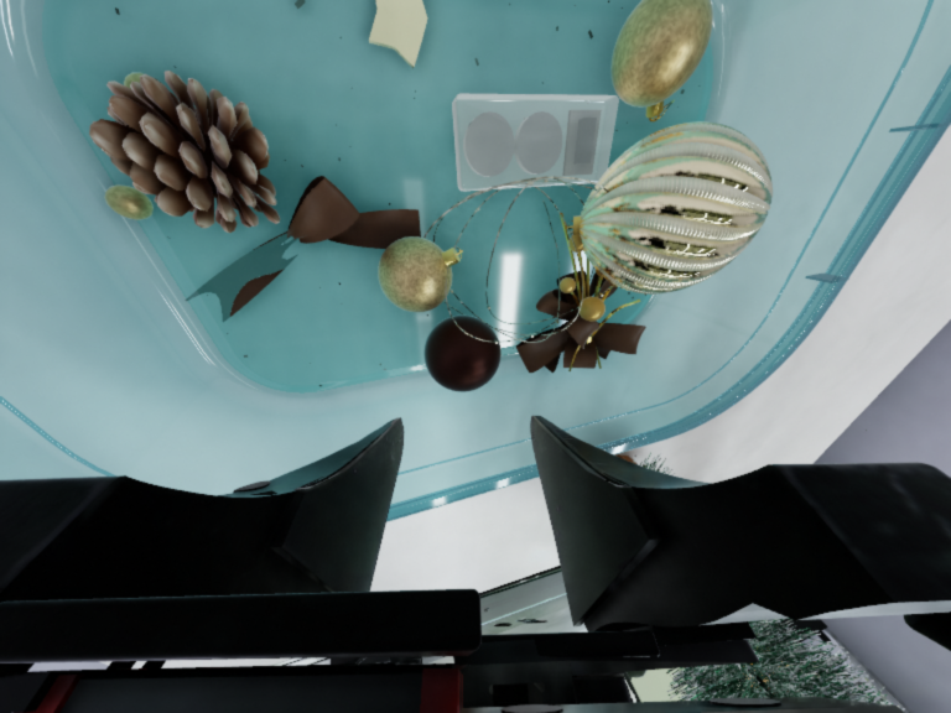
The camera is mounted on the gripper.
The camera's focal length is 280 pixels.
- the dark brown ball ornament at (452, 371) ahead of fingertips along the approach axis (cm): 2.6
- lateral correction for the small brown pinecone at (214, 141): left
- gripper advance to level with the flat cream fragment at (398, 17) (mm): 94
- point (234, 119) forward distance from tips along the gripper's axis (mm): 42
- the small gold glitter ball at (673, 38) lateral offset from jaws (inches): right: 3.5
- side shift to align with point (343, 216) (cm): left: 5.7
